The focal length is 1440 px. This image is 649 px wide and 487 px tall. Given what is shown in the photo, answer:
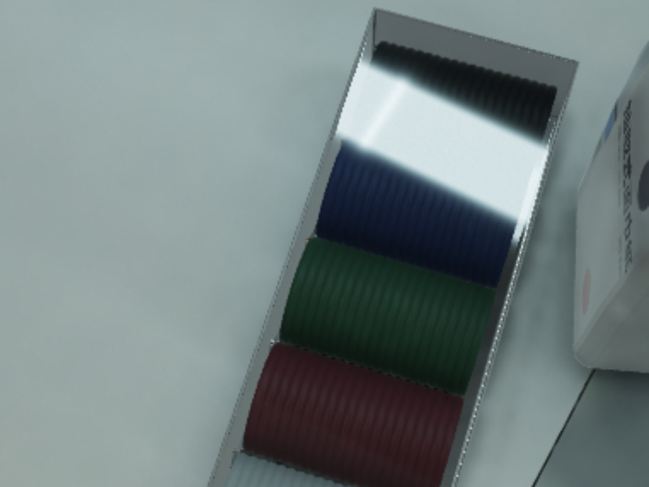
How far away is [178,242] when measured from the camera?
21.03 inches

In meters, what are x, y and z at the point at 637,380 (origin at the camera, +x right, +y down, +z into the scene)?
(0.112, 0.049, 0.517)

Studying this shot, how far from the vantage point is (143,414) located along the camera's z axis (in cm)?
51.3

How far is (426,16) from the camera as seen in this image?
1.852 ft

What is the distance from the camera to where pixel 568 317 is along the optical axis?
0.524 m

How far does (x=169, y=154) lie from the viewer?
0.546 meters

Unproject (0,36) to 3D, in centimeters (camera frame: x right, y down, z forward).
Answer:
(-12.7, -8.1, 56.2)

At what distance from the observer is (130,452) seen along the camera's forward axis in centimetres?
50.9

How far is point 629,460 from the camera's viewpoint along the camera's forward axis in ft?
1.665

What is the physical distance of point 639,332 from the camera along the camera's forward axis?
1.528ft

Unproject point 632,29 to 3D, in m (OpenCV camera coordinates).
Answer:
(0.120, -0.083, 0.562)

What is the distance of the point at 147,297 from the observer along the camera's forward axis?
52.7 cm
